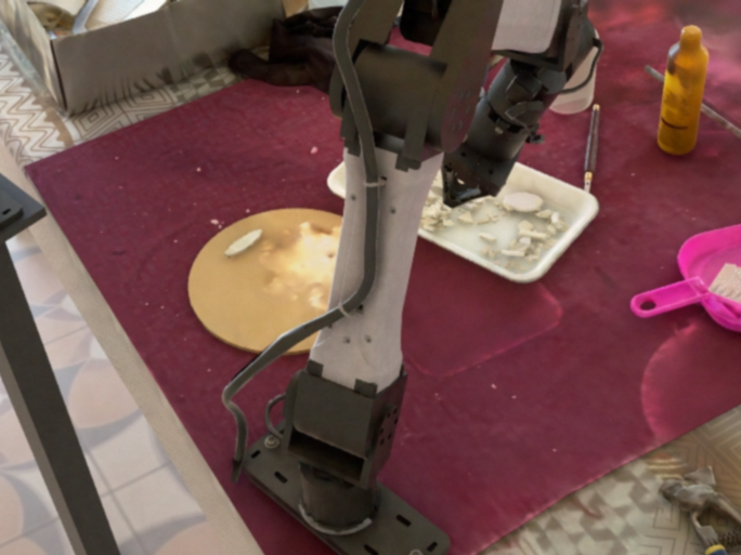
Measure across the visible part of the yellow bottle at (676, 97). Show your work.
Actual size ≈ 4.1 cm
Endpoints: (663, 95), (701, 101)
Size in pixels = √((701 - 663)² + (101 - 95)²) = 38 px
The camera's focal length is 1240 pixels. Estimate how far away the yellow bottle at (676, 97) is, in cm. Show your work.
Depth = focal length · actual size / size in pixels = 1240 · 4.1 / 38 = 133.8 cm
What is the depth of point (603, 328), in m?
1.222
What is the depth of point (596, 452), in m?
1.123
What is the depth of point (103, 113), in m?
1.492
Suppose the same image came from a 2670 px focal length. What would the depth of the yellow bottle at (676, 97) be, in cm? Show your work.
Depth = focal length · actual size / size in pixels = 2670 · 4.1 / 38 = 288.1 cm
